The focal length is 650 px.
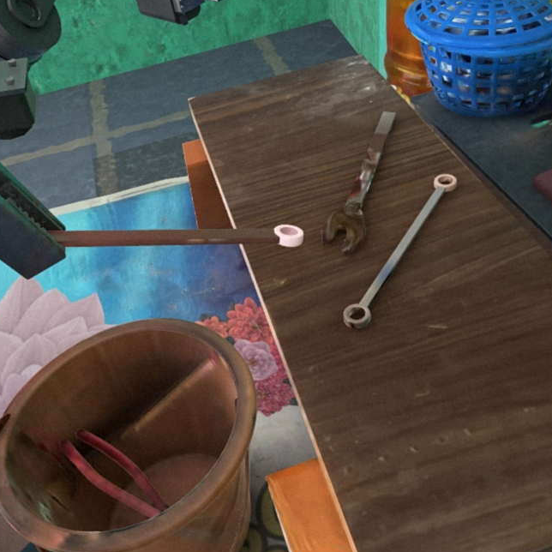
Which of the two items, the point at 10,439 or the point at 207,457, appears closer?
the point at 10,439

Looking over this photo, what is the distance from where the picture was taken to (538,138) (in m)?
0.831

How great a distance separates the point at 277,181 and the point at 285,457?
249 millimetres

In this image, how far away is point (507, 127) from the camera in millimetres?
860

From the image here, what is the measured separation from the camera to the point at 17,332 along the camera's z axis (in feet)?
2.287

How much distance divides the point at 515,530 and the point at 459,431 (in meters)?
0.064

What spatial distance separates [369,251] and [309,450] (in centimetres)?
17.5

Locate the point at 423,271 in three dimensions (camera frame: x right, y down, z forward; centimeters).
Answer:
(11.1, -0.4, 49.1)

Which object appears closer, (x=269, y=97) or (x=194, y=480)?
(x=194, y=480)

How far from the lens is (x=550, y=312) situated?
17.49 inches

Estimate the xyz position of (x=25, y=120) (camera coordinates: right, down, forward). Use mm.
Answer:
(-102, -64, 265)

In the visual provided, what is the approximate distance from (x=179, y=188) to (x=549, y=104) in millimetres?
515

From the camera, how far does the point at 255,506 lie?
0.517 metres

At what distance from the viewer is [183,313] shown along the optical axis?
682mm

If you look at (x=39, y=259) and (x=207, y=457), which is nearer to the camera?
(x=39, y=259)

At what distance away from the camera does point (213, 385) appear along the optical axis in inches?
19.04

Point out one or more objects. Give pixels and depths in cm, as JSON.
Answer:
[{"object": "pliers", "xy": [143, 484], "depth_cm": 47.8}, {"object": "ring spanner", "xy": [279, 236], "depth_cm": 35.1}, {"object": "blue plastic basket", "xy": [460, 91], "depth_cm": 85.6}, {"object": "open spanner", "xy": [345, 218], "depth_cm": 53.8}]

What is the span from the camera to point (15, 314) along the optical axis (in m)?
0.718
